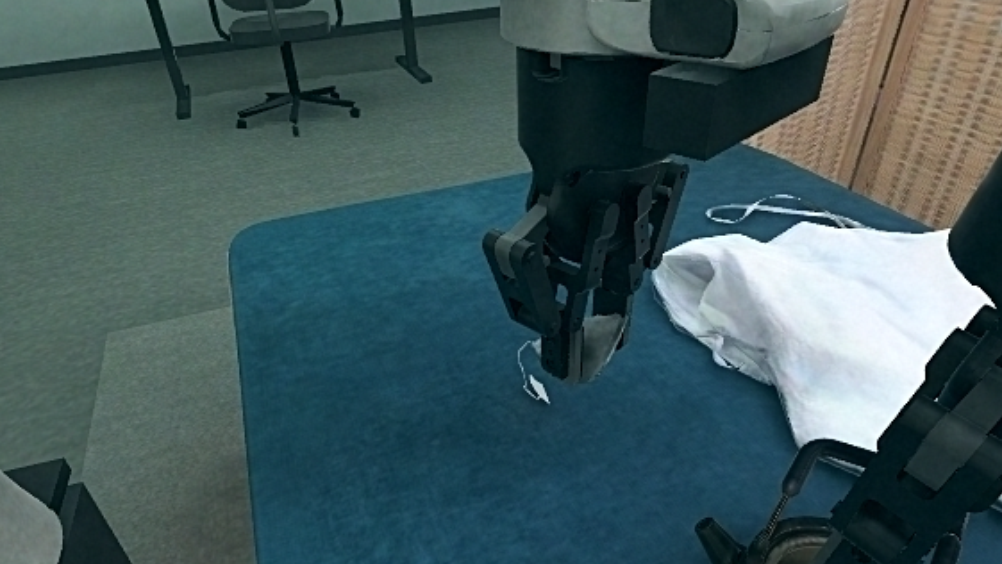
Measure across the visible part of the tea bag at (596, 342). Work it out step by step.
Real size ≈ 4.1 cm
Edge pixels: (580, 383), (607, 316)
Size in the image = √((607 − 580)² + (383 − 316)²) = 72 px
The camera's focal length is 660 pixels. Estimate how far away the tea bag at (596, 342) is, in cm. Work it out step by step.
Depth = focal length × real size ÷ size in the image = 660 × 4.1 ÷ 72 = 37.6 cm
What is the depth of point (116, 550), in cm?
49.3
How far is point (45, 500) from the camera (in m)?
0.431
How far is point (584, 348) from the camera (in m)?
0.366
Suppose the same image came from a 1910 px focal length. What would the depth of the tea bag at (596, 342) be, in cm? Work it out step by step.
Depth = focal length × real size ÷ size in the image = 1910 × 4.1 ÷ 72 = 108.8 cm
